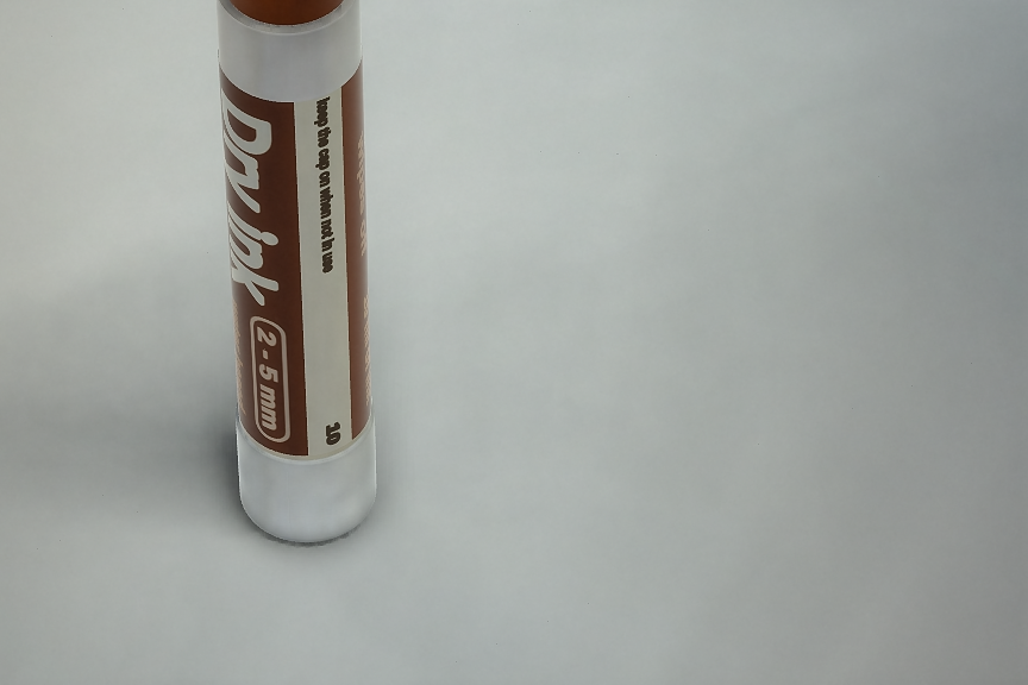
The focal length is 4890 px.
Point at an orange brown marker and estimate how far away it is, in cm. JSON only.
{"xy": [286, 324], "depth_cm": 60.6}
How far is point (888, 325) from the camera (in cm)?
66.2
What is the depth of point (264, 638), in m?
0.63
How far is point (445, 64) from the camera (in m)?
0.70
